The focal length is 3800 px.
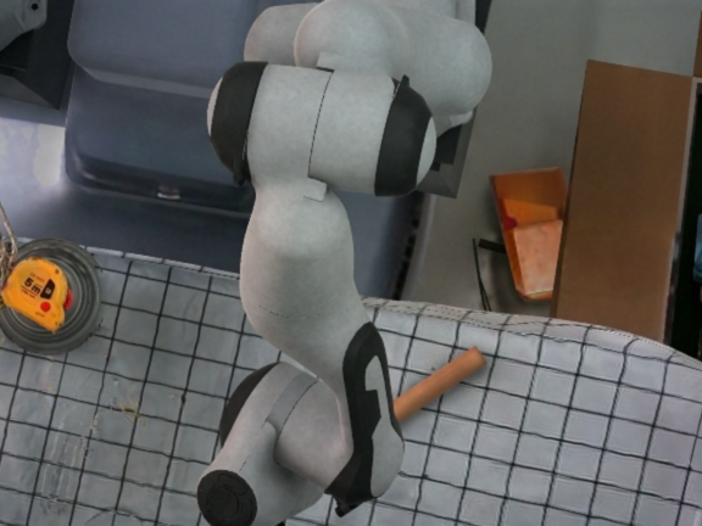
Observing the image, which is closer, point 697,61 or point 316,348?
point 316,348

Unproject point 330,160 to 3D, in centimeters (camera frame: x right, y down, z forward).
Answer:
(-1.9, -9.7, 359.3)

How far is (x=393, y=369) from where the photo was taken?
426.9 centimetres

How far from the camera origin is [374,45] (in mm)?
3657

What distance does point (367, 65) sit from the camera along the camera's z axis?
3.653 metres

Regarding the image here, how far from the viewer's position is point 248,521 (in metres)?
3.862

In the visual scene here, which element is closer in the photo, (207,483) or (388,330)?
(207,483)

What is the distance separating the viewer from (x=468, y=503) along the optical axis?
4255 millimetres

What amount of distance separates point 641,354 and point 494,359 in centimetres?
16.5

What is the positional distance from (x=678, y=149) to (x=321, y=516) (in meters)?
0.632

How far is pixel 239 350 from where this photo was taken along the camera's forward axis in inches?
168.80

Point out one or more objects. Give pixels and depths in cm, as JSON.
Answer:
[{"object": "yellow tape measure", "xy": [51, 296], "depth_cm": 423.3}, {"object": "wooden stick", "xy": [429, 389], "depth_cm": 424.3}]

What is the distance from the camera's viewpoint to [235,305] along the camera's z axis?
168.86 inches

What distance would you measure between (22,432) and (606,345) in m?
0.667

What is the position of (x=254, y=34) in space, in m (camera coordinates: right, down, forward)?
(-0.100, -0.236, 3.930)

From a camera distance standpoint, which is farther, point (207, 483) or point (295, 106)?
point (207, 483)

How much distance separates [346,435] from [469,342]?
489mm

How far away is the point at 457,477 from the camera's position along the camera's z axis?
13.971 feet
